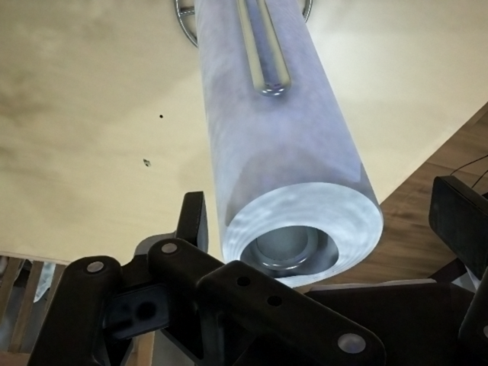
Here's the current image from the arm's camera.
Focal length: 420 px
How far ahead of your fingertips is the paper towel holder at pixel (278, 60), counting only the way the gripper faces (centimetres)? 4.0 centimetres
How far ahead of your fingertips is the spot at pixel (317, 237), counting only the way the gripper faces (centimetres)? 1.8 centimetres
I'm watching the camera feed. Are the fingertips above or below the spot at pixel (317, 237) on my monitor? above
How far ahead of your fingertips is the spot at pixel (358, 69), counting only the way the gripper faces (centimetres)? 30.3 centimetres
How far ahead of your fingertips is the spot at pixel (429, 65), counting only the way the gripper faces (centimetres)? 30.5 centimetres
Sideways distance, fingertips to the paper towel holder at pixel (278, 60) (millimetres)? 10 millimetres to the left
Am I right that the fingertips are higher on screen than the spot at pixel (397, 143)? no
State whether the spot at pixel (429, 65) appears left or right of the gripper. right
